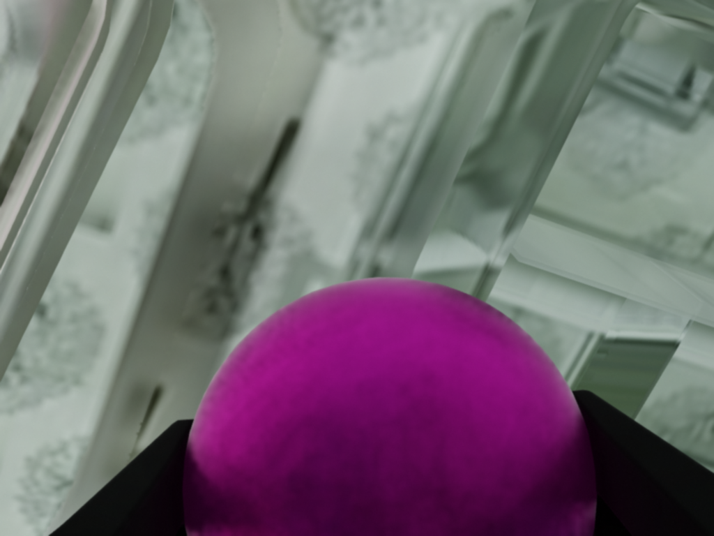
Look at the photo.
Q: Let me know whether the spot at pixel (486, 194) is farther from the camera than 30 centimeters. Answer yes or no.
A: no
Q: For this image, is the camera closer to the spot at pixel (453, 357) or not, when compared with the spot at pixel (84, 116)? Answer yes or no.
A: yes
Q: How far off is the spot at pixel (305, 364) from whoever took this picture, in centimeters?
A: 9.2
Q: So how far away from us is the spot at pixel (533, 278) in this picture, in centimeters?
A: 24.1
